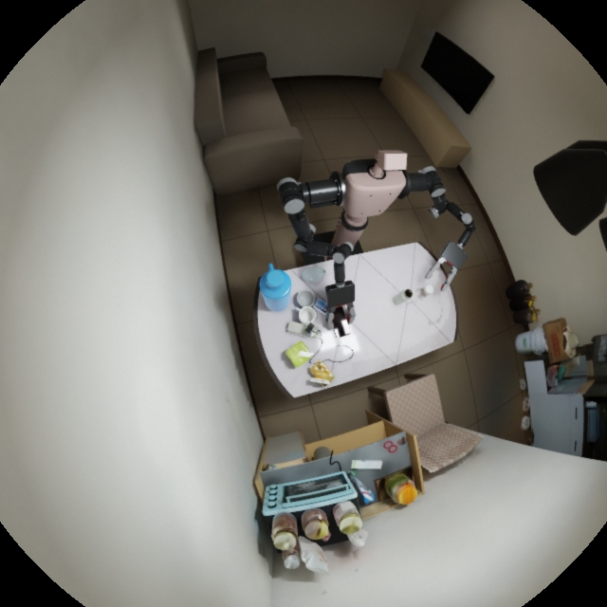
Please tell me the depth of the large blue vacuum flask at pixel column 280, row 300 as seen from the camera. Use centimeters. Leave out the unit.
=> 117.4
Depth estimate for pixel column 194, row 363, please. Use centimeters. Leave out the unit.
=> 90.0
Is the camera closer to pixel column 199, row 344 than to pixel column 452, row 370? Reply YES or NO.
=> YES
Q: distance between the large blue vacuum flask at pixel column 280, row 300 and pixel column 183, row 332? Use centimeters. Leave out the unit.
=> 46.8
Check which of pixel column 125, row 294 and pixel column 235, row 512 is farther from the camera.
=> pixel column 235, row 512
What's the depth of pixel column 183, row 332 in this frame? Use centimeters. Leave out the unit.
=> 86.4
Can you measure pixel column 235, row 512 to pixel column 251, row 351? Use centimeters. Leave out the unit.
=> 142.5
